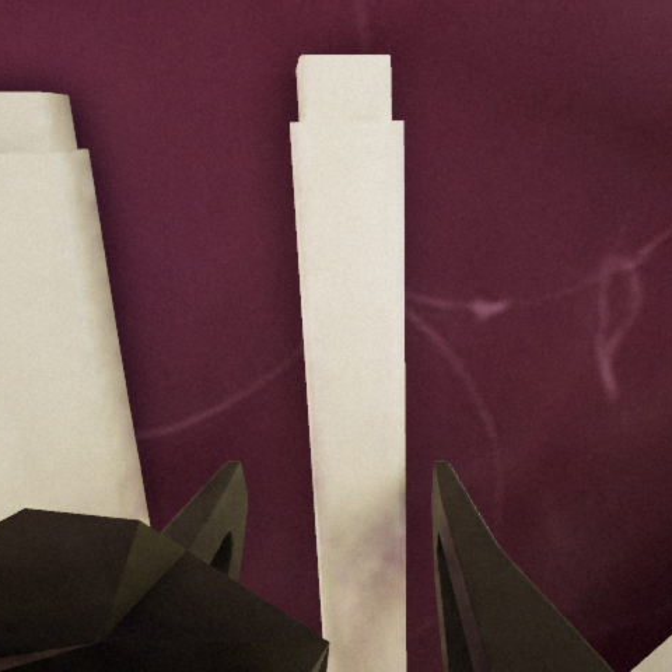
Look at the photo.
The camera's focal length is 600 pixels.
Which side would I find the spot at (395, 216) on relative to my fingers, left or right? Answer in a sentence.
Pretty sure it's right.
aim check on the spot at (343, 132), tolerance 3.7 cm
nope
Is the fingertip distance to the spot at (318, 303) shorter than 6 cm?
yep
